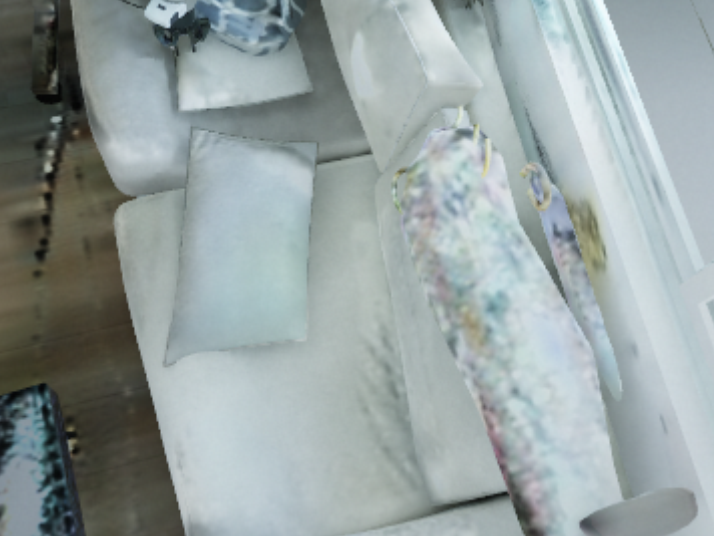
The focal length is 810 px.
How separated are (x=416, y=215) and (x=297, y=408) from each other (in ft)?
1.78

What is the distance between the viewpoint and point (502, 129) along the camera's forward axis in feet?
5.92

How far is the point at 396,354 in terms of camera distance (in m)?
1.96

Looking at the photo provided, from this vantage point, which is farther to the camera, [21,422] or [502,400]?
[21,422]

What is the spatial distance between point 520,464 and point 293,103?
45.27 inches

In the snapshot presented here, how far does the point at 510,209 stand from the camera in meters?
1.63

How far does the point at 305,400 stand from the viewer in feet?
6.15

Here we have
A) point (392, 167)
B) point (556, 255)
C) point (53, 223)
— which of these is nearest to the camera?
point (556, 255)

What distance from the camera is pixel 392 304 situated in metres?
2.00

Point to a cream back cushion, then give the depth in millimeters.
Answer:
(384, 75), 1840 millimeters

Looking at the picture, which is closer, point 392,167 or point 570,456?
point 570,456

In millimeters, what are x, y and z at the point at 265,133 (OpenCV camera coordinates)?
(-240, -354, 2131)

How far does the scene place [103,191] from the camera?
94.07 inches

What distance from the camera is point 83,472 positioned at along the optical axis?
2106 mm

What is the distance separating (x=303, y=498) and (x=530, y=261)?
0.72 meters

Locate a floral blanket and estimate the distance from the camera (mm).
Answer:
(492, 274), 1582 mm

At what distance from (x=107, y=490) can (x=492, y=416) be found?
1.11 metres

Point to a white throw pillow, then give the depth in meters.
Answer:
[255, 235], 1.879 meters

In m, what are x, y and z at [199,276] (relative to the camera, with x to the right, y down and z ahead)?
(-0.358, 0.018, 1.838)

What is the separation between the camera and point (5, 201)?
7.676ft
